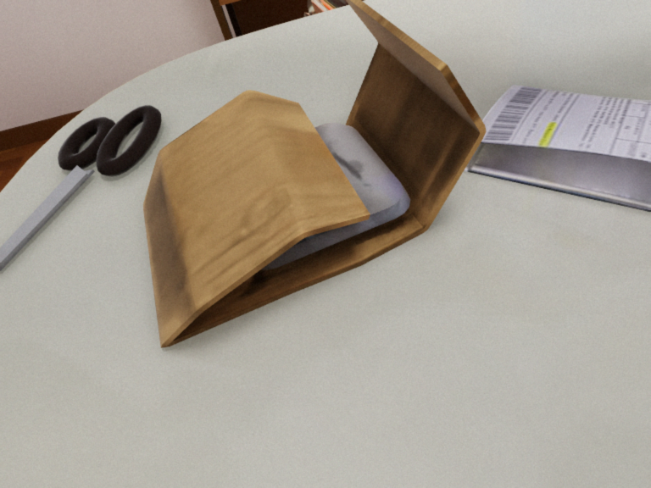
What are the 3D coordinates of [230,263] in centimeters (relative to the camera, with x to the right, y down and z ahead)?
(-4.0, 0.8, 17.6)

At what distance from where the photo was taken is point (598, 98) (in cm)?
23.9

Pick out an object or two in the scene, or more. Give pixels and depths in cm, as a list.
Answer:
- folded brown cardboard [202,255]: 18.5 cm

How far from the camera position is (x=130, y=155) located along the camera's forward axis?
289mm

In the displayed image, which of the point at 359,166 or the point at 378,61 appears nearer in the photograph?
the point at 359,166

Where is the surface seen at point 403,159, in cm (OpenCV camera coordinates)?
(4.1, -4.5, 22.2)

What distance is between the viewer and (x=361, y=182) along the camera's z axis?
20.3cm

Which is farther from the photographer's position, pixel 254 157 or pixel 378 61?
pixel 378 61

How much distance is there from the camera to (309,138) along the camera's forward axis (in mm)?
222

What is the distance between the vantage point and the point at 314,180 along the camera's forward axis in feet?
0.64

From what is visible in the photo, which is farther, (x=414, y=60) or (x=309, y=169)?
(x=309, y=169)

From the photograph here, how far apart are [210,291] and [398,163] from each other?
0.391 feet

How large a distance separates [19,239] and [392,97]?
23.9 centimetres

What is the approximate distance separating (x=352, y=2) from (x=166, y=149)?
129mm

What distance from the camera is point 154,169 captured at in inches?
9.82

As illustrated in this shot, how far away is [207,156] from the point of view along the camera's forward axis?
22.4 centimetres

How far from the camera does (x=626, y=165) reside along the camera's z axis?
0.21 meters
